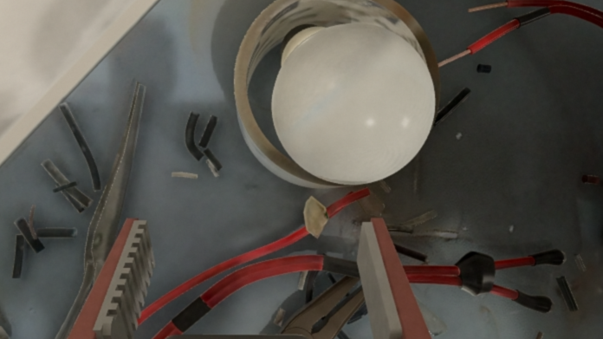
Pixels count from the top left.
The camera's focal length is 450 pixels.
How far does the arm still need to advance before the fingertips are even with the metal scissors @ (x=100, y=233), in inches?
1.8 in
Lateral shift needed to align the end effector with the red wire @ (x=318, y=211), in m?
Right by 0.028 m
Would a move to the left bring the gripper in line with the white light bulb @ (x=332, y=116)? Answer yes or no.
No
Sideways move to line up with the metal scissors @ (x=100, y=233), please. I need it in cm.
Left by 7.5 cm
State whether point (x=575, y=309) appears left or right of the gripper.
Right
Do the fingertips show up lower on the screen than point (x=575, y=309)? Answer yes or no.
No
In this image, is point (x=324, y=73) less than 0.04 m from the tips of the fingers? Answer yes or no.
No
